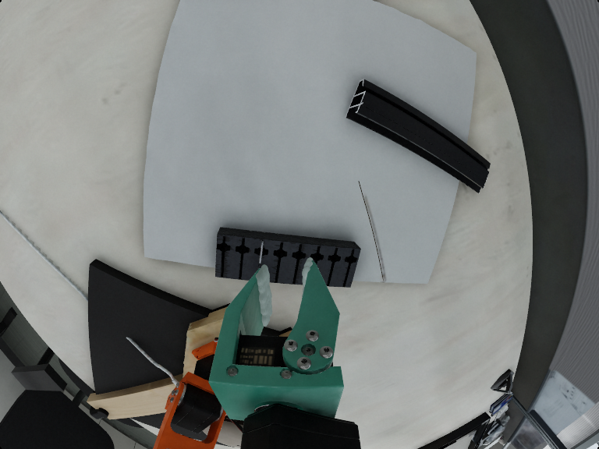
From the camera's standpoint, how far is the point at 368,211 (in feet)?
0.718

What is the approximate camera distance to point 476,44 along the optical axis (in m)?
0.195

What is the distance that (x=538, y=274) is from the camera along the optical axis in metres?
0.303

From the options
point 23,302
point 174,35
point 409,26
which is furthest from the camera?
point 23,302

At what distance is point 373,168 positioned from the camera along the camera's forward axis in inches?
8.18

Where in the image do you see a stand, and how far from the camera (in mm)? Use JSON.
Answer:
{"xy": [496, 387], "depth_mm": 435}

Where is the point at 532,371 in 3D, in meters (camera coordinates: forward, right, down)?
(0.372, 0.576, 0.364)

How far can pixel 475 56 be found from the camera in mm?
185

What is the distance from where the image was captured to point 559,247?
238 mm

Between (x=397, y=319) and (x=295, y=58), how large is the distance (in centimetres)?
29.7

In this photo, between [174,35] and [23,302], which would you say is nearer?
[174,35]

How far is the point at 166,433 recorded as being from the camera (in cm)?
12.5

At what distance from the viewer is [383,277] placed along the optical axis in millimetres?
243

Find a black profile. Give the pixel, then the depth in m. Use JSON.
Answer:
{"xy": [364, 107], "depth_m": 0.165}

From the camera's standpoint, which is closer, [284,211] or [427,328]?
[284,211]

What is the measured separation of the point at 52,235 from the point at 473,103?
1.609 ft

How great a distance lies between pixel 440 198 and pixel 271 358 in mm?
216

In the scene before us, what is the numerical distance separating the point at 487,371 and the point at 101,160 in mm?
743

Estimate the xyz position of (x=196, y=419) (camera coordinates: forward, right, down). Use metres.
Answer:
(0.153, -0.082, 0.157)
